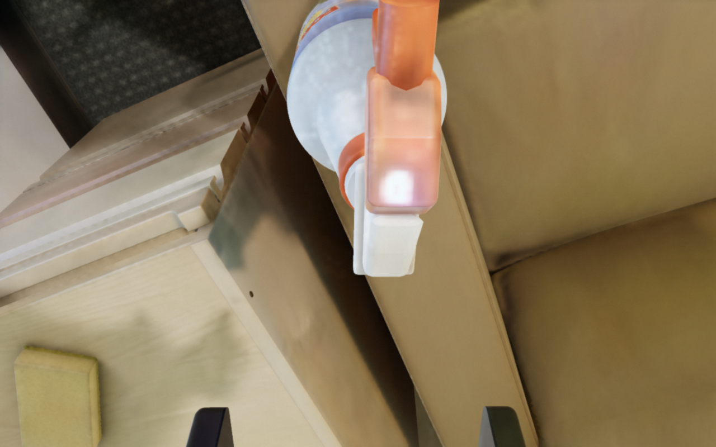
[request] Which is the closer of the two, the surface at [43, 131] or the surface at [442, 307]?
[reply] surface at [442, 307]
[request] Which is the closer of the two, the surface at [547, 319] or the surface at [90, 346]?
[reply] surface at [90, 346]
[request] Which is the closer of the two, the surface at [280, 358] or the surface at [707, 205]?
[reply] surface at [280, 358]
[request] how far is it the surface at [280, 358] to the surface at [442, 307]
Answer in millimetres.
[reply] 159
[request] The surface at [34, 161] — depth, in millimetres?
[reply] 1043
[request] Find the real distance, not the image one, between the surface at [43, 131] and the surface at [547, 319]. Answer in millimetres.
[reply] 921
